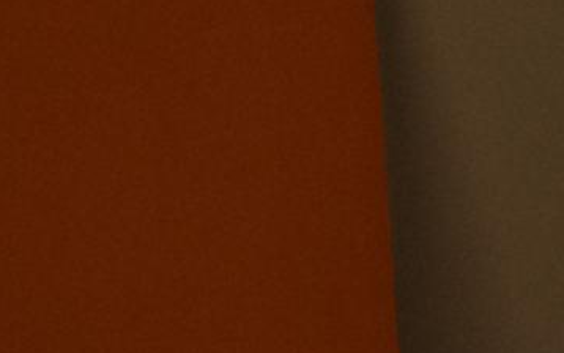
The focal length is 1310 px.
[request] Need depth of the spot at pixel (400,161) from the camera. Report lengths in centimetres. Answer in a sentence.
[reply] Along the camera's viewing axis, the spot at pixel (400,161) is 44.0 cm out.
[request] How much distance lies between the spot at pixel (44,199) and the spot at pixel (355,260), point to point, in centimetres? Answer in a sentence.
[reply] The distance separating the spot at pixel (44,199) and the spot at pixel (355,260) is roughly 11.0 cm.
[request] Based on this photo, what's the distance between the spot at pixel (400,161) and the spot at pixel (438,191), in centimetres? Answer in a sentence.
[reply] Measured point to point, the spot at pixel (400,161) and the spot at pixel (438,191) are 2.4 cm apart.
[request] Let me know the depth of the spot at pixel (355,260). Report lengths in centimetres. Answer in a sentence.
[reply] The photo places the spot at pixel (355,260) at a depth of 44.4 cm.
